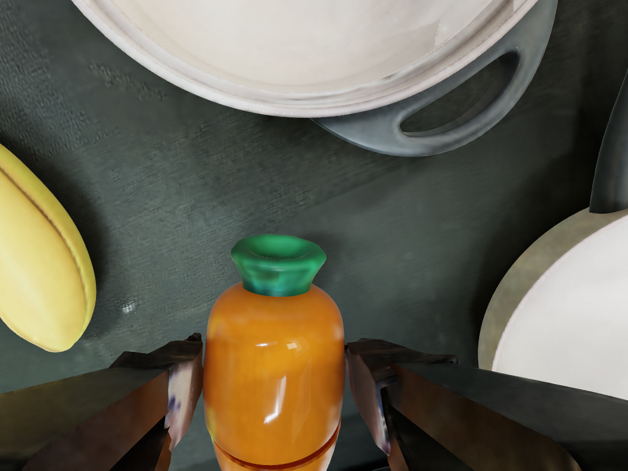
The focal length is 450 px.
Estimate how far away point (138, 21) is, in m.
0.105
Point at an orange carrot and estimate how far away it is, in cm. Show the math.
Position in the image: (291, 326)
Edge pixels: (268, 465), (282, 234)
Size in the image = √((282 - 268)² + (465 - 234)²) = 231 px
Physical size ≈ 5.3 cm
Distance from the camera = focal length · physical size / size in the image = 450 · 5.3 / 231 = 10.3 cm
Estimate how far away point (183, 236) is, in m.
0.164
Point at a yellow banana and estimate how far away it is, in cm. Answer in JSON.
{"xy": [9, 210], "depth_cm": 13.0}
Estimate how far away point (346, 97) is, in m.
0.102
